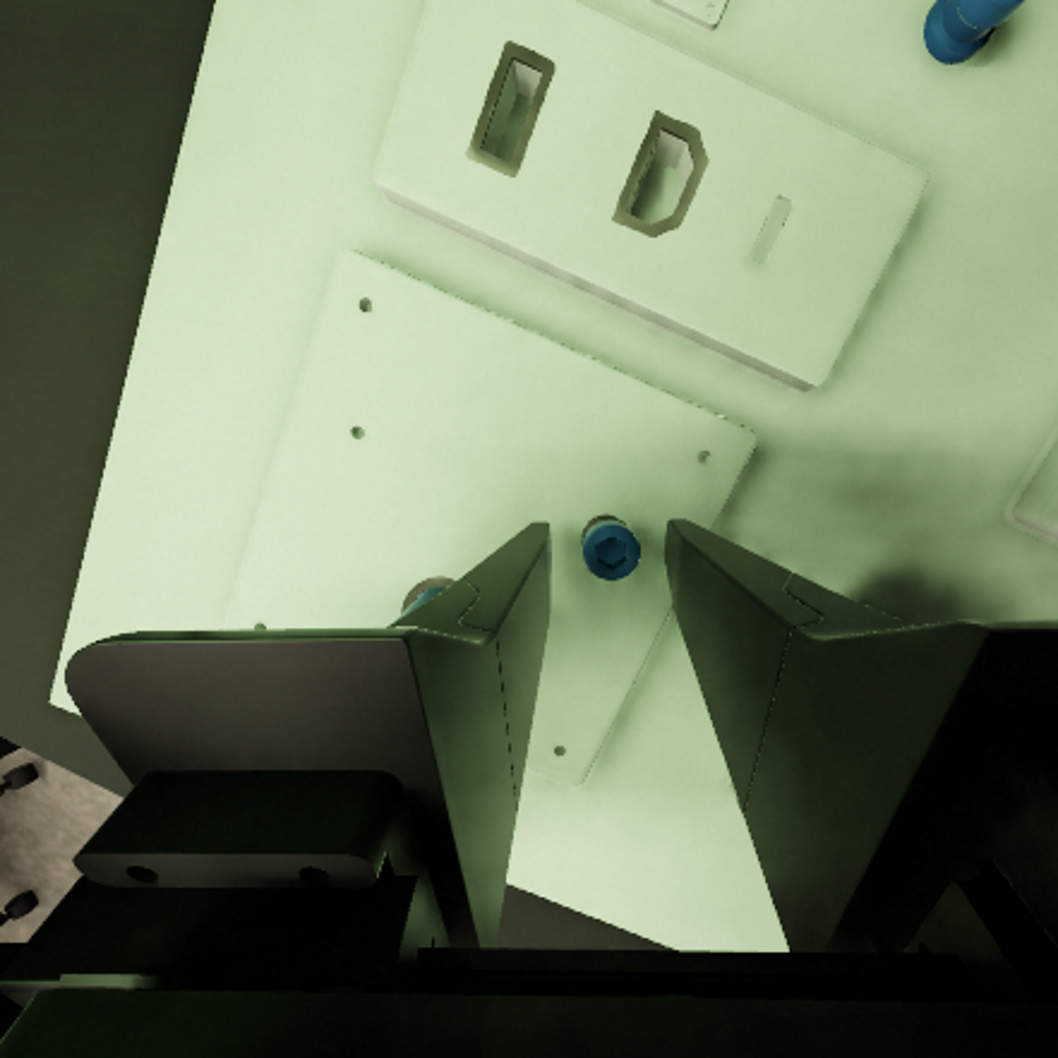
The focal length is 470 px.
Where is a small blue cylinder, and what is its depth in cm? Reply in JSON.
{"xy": [963, 17], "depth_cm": 9.8}
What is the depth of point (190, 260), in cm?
12.1
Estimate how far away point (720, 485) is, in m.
0.12
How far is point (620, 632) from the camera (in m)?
0.13
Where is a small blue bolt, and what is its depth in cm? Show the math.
Position in the image: (600, 550)
Endpoints: (611, 521), (611, 579)
Size in the image = 579 − 521 = 58 px
Real size ≈ 1.3 cm
Distance from the camera = focal length × real size / size in the image = 470 × 1.3 / 58 = 10.5 cm
